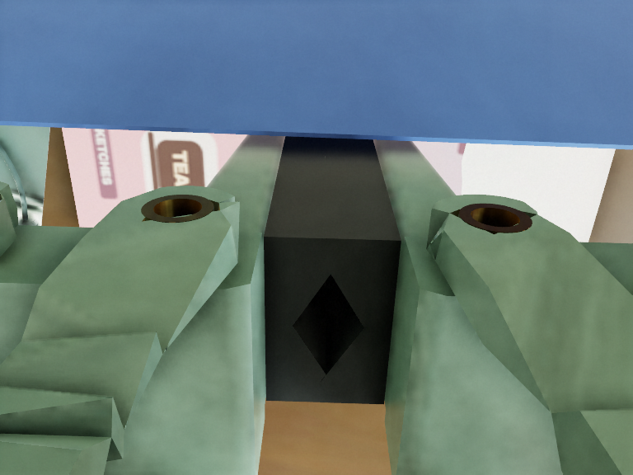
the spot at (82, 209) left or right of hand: Left.
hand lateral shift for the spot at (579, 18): Right 4 centimeters.
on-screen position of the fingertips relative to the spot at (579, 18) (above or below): Below.
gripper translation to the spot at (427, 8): Right 2 centimeters, up 3 centimeters, forward 1 centimeter.
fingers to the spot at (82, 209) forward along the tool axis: 12 centimeters.
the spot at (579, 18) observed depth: 10 centimeters.
